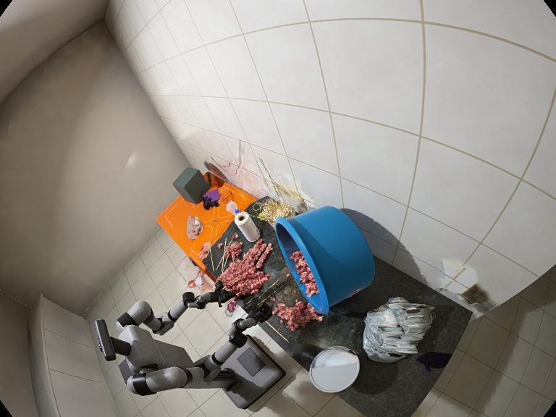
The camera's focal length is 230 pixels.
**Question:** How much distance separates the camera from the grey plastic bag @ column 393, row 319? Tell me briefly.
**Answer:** It's about 84.7 cm away.

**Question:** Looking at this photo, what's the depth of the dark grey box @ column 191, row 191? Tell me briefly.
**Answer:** 199.4 cm or so.

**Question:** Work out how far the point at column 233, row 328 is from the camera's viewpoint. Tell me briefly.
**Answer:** About 86.1 cm.

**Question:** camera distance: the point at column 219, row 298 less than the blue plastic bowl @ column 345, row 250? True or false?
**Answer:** false

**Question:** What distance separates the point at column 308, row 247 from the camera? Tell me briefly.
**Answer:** 83.8 cm or so.

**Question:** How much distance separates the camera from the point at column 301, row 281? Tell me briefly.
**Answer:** 120.9 cm, roughly.

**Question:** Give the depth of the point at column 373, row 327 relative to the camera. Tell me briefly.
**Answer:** It's 85.5 cm away.

